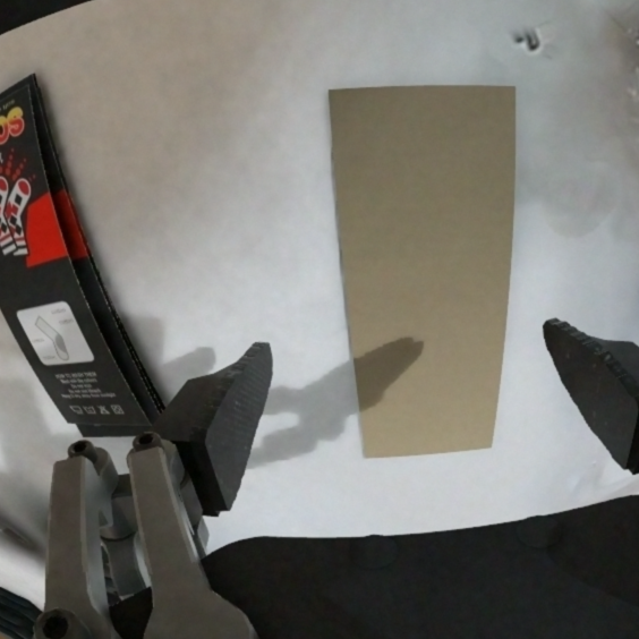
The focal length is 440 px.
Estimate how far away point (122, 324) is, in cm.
17.6
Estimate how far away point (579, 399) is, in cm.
10.0
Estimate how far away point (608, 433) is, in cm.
8.3
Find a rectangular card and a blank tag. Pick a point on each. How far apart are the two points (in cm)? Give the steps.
Rectangular card: pixel (2, 211), depth: about 14.3 cm
Blank tag: pixel (439, 211), depth: about 16.1 cm
Difference across the image: about 18.9 cm
Depth difference = 16.1 - 14.3 = 1.8 cm
Total distance = sqrt(difference across the image^2 + depth difference^2) = sqrt(18.9^2 + 1.8^2) = 19.0 cm
